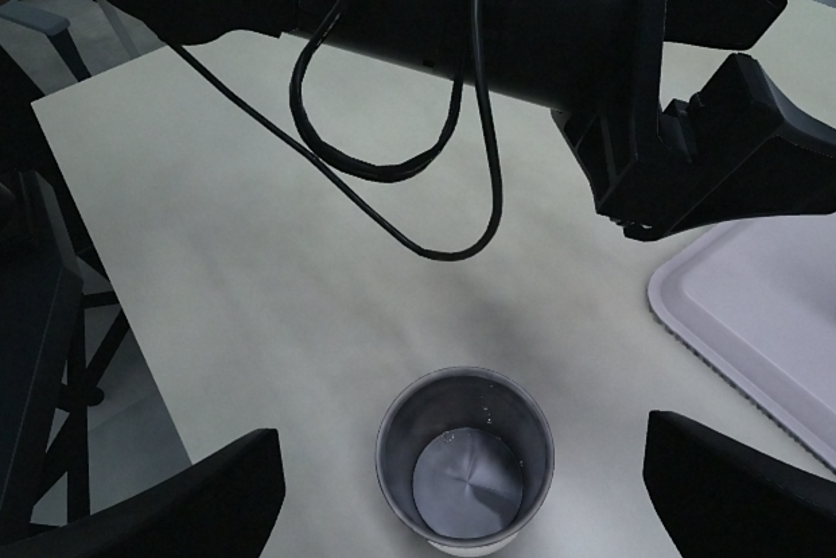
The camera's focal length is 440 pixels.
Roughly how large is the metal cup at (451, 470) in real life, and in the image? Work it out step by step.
Physical span ≈ 6.9 cm
Edges: (401, 521), (528, 393)
Span in pixels = √((528 − 401)² + (521 − 393)²) = 180 px
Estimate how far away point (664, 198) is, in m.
0.120
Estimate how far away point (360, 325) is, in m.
0.297
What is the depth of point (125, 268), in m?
0.337
